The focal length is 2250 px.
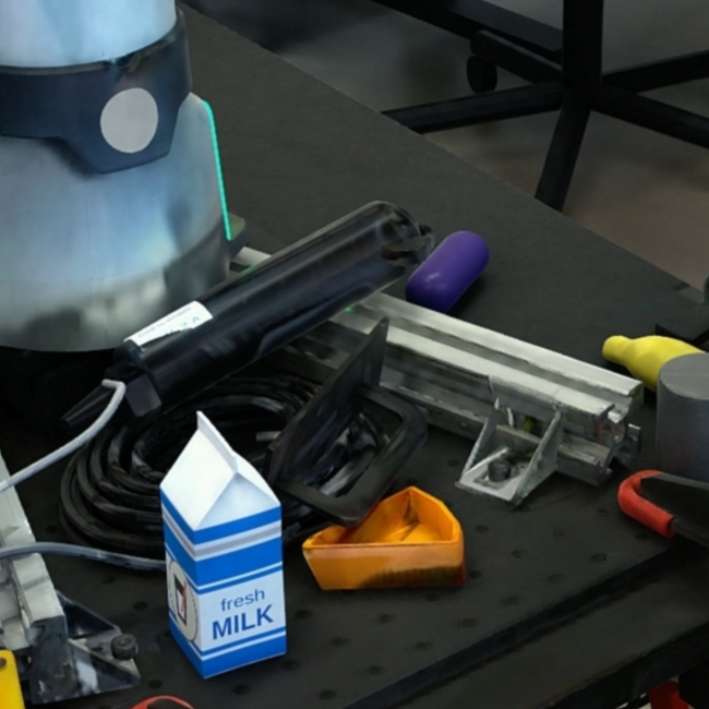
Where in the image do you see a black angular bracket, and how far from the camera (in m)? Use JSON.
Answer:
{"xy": [333, 410], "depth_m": 1.035}

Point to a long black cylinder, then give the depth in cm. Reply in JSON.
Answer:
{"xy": [359, 253], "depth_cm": 110.3}

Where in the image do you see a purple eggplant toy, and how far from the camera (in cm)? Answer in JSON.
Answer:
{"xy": [461, 257], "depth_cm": 123.8}

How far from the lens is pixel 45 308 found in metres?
1.074

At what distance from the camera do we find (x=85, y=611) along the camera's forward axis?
0.959m

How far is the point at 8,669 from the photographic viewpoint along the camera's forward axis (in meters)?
0.870

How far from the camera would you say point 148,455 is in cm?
109.0

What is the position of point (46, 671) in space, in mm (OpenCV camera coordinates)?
(-126, 130, 919)

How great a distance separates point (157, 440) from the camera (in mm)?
1073

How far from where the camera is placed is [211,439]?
91.7 cm

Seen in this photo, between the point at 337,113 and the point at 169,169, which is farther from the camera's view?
the point at 337,113

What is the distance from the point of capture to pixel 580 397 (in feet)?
3.439

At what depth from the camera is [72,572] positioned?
1013mm

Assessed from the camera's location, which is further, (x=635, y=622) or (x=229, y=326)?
(x=229, y=326)

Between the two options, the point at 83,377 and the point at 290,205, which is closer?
the point at 83,377

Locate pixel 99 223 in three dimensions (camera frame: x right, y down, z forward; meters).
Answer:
(-0.120, -0.062, 1.060)

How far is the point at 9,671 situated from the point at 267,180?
1.910ft

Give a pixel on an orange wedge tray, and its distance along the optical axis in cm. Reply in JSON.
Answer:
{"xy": [385, 555], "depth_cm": 98.2}

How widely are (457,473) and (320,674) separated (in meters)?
0.165

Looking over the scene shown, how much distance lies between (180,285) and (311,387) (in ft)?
0.269

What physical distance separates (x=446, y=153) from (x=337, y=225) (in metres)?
0.321
